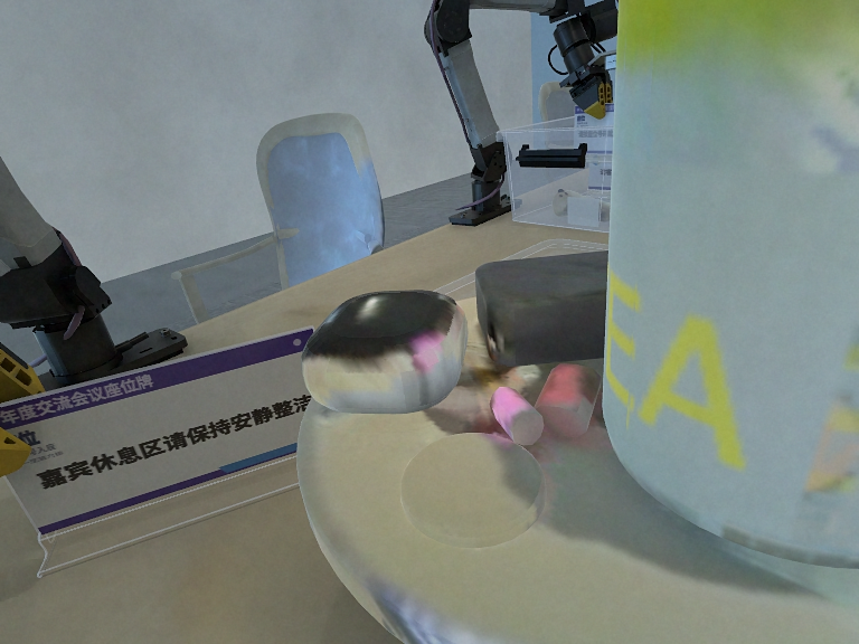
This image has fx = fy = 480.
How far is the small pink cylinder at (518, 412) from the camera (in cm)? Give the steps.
True size ≈ 1.0 cm
Edge pixels: (503, 428), (528, 403)
Apparent size = √((528 − 503)² + (428 − 403)²) = 35 px
Depth = focal length × true size ÷ apparent size = 480 × 1.0 ÷ 35 = 13.7 cm
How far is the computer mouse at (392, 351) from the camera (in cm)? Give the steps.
True size ≈ 5.2 cm
Edge pixels: (301, 351), (465, 351)
Apparent size = 465 − 301 = 164 px
Depth = focal length × true size ÷ apparent size = 480 × 5.2 ÷ 164 = 15.2 cm
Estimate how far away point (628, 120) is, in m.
0.092
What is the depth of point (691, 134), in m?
0.077
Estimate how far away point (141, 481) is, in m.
0.331
